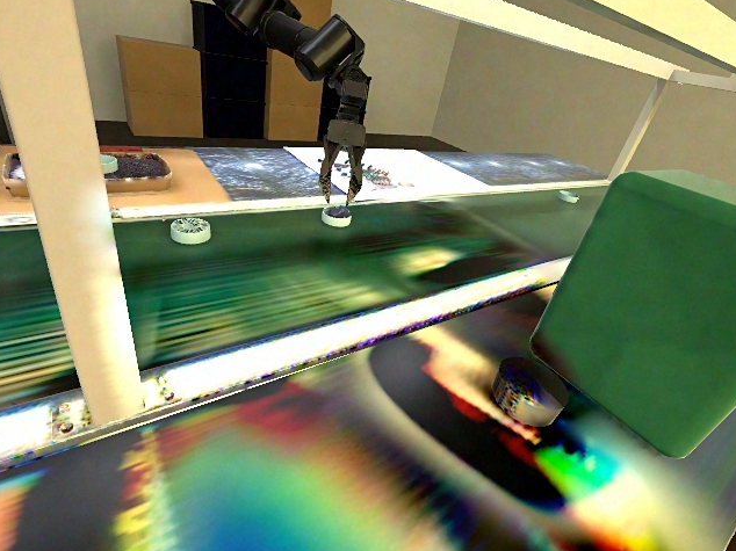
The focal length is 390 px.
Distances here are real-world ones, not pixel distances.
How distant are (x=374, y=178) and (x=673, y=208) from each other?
31.62 inches

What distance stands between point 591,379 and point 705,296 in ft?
0.529

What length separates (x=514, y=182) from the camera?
4.730 feet

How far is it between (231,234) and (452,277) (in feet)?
1.405

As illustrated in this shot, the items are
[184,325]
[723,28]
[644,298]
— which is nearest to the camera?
[644,298]

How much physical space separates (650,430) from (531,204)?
0.940 m

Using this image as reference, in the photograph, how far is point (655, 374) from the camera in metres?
0.425

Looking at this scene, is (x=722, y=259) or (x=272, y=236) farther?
(x=272, y=236)

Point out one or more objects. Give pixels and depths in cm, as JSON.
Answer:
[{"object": "pale green fan grille", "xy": [178, 225], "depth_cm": 68.3}, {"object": "short black cylinder", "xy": [536, 391], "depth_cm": 44.8}, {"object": "shallow tray", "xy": [156, 185], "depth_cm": 80.5}, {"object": "green rectangular block", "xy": [656, 357], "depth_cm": 42.1}]

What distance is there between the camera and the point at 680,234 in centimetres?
38.6

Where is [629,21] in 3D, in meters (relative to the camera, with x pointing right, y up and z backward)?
(0.341, 0.331, -0.502)

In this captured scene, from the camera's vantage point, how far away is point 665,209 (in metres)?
0.392

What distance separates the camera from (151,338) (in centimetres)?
47.5

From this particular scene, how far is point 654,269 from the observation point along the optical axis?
0.409 m

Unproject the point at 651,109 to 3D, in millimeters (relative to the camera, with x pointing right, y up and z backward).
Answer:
(1183, 693, -1609)

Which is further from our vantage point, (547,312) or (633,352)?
(547,312)

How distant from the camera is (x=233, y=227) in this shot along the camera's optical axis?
2.481 ft

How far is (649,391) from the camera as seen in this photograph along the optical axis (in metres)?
0.433
